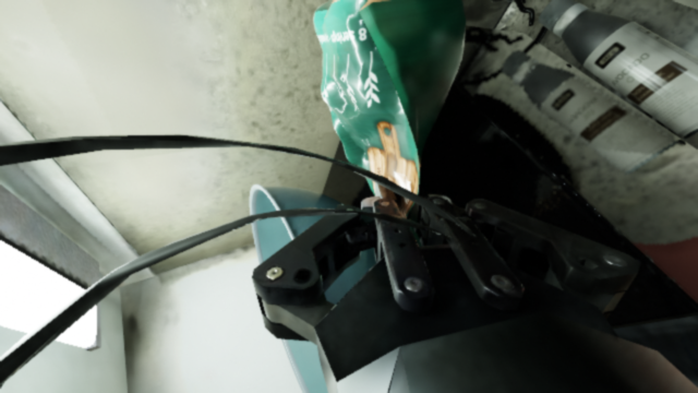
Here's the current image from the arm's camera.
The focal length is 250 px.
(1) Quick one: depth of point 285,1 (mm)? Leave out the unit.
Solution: 244
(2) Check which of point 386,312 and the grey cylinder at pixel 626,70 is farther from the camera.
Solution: grey cylinder at pixel 626,70
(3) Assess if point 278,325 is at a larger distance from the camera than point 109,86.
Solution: no
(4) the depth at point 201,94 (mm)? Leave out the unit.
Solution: 275
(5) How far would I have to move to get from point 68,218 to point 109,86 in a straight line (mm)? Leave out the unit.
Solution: 200
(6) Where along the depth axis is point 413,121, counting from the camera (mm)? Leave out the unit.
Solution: 115
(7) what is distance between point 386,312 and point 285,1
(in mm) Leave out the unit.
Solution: 288
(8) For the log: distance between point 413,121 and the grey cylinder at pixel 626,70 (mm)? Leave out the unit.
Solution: 320
